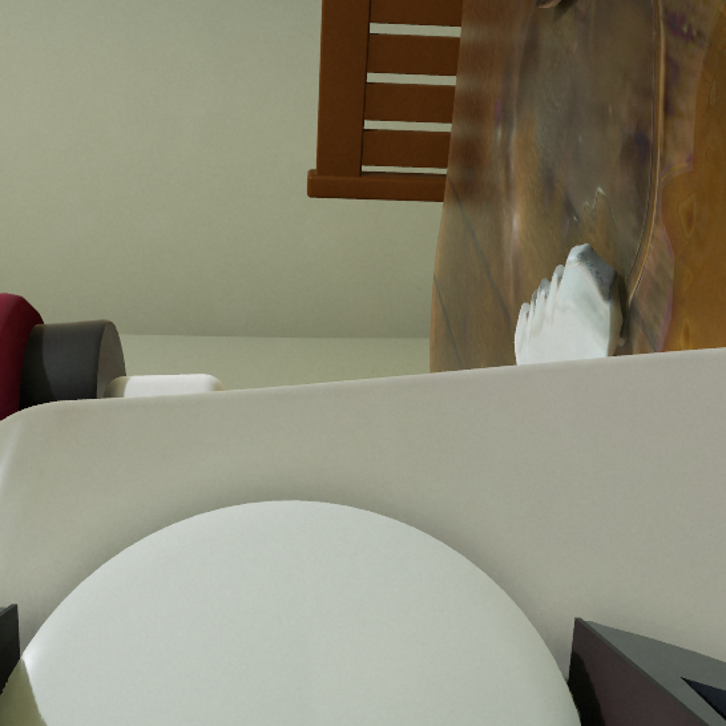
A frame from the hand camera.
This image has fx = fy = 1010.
Guess how far the point at (721,622) is from the lens.
(A) 11.0 inches
(B) 5.4 inches
(C) 7.7 inches
-> (B)
Let me know the depth of the point at (146,624).
(A) 1.0 inches
(B) 4.2 inches
(C) 0.5 inches
(D) 2.1 inches
-> (B)
Between the point at (371,391) and the point at (674,649), which is at greater depth?
(A) the point at (371,391)
(B) the point at (674,649)
-> (A)
i need the depth for the point at (339,701)
(A) 2.1 inches
(B) 4.1 inches
-> (B)
How far away from the viewer does the point at (266,592) sit?
(A) 4.4 inches
(B) 6.7 inches
(C) 10.2 inches
-> (A)
What is the distance between the camera and the point at (378,714)?
(A) 4.0 inches
(B) 8.4 inches
-> (A)
